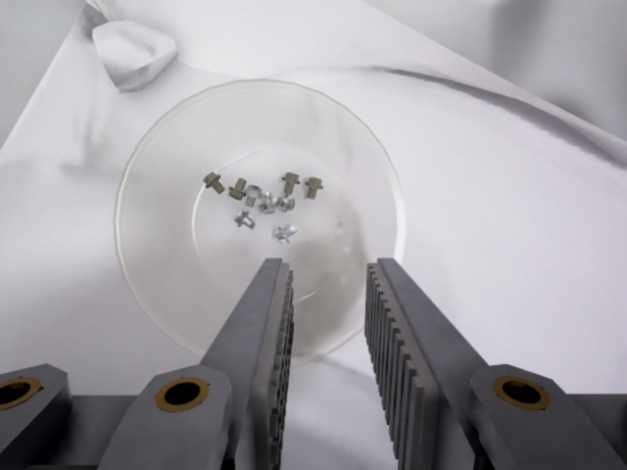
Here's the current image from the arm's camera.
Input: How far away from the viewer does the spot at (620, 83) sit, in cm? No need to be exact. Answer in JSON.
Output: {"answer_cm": 21}
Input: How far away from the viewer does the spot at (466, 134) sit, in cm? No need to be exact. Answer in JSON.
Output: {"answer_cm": 16}
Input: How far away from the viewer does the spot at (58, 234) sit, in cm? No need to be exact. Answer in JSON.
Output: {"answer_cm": 15}
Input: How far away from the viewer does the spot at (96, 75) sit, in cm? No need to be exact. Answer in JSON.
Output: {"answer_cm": 15}
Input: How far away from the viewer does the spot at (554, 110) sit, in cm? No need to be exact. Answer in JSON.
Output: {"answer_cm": 14}
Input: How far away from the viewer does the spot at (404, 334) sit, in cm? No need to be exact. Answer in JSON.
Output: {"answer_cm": 7}
